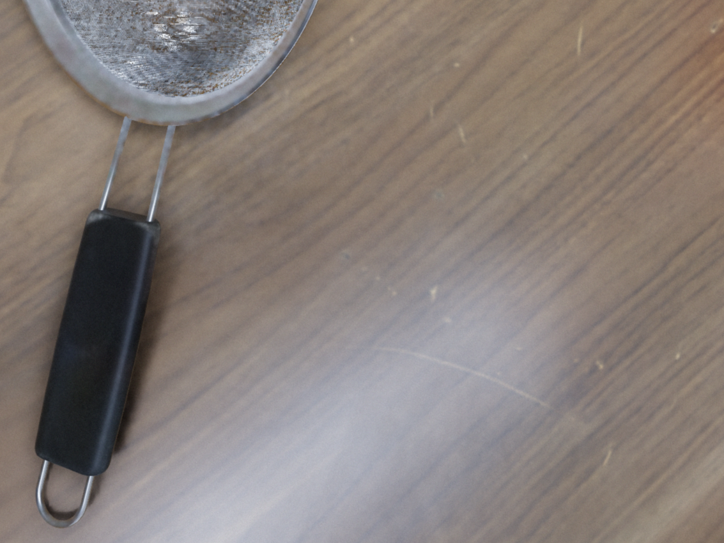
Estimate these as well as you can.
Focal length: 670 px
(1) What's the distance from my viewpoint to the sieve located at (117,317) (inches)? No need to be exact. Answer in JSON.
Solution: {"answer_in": 9}
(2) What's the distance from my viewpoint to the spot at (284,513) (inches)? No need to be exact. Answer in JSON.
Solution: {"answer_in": 10}
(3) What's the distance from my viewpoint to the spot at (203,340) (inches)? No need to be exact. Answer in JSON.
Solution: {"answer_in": 10}
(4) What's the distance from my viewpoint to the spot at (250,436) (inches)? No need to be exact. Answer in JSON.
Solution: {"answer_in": 10}
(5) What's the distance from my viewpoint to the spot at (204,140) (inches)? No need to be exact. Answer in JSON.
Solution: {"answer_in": 10}
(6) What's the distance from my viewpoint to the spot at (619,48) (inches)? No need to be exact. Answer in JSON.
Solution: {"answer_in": 11}
